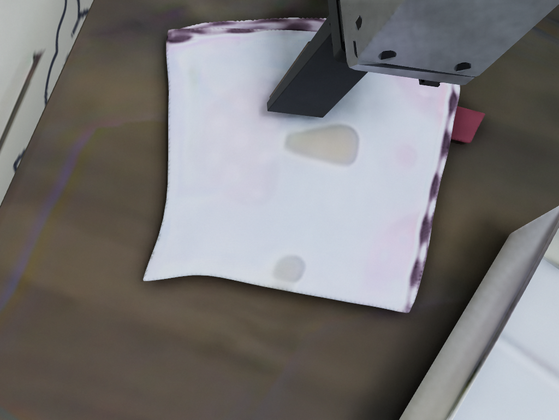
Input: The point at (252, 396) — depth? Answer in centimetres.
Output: 34.9 centimetres
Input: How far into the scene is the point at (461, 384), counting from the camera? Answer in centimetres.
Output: 28.9 centimetres
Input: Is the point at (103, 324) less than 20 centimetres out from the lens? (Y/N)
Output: N
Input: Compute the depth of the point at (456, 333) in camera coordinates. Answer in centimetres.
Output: 34.0 centimetres
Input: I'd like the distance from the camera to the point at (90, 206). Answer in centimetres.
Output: 36.4 centimetres
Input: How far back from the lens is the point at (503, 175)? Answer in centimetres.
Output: 37.9 centimetres
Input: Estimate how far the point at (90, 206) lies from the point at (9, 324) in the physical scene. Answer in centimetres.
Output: 6.2 centimetres
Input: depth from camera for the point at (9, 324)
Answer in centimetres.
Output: 35.0 centimetres
